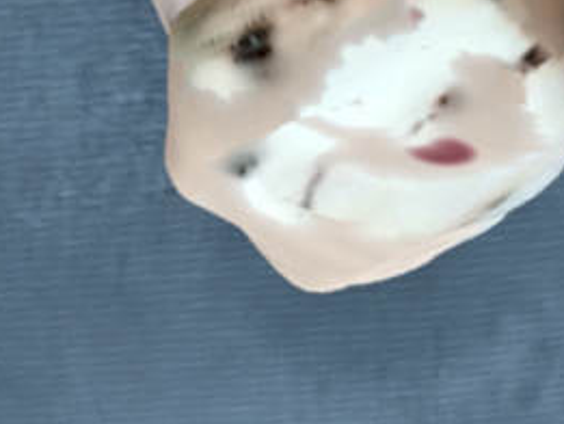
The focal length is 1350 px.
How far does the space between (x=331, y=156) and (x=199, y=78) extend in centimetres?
1.3

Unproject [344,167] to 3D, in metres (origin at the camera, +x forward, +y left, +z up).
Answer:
(0.118, -0.005, 0.004)

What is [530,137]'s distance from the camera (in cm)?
10.8

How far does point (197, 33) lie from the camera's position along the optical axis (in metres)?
0.116

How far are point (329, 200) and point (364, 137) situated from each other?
11 mm

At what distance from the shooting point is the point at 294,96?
0.363ft

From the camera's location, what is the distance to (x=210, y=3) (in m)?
0.116

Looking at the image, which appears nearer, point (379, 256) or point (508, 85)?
point (508, 85)

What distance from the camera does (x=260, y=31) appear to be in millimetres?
111

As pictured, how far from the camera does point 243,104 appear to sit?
11.4 cm

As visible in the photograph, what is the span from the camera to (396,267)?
5.62 inches

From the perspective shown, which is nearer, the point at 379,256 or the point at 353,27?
the point at 353,27

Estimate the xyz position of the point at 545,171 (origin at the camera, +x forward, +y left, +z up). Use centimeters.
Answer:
(11.9, -2.4, 0.4)

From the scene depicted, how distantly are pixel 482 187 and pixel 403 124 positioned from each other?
0.044 feet

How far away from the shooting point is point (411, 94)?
10.5cm

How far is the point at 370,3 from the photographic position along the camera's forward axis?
0.103 metres

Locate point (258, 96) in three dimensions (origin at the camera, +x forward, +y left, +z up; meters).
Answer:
(0.113, 0.002, 0.010)

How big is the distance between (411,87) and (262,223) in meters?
0.026
